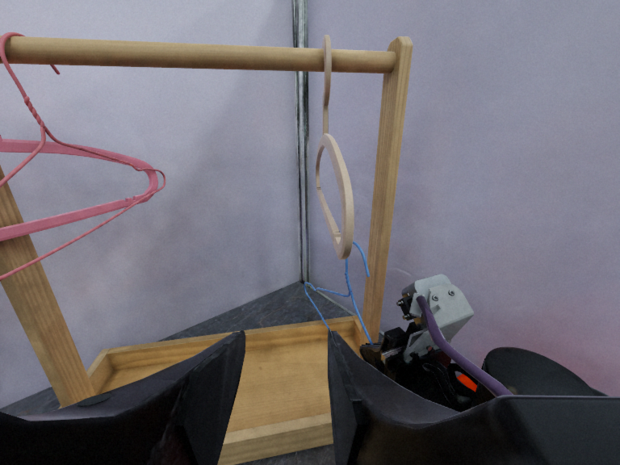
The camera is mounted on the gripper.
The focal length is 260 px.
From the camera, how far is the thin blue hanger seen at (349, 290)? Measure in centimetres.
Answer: 38.9 centimetres or so.
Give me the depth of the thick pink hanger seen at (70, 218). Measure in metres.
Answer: Maybe 0.376 metres.
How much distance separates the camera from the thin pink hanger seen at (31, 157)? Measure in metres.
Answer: Its depth is about 0.285 metres.
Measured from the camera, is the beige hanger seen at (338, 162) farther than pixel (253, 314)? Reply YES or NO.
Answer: NO
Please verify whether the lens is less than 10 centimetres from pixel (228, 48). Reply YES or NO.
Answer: NO
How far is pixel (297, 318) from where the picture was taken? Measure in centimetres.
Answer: 71.0 centimetres, roughly.
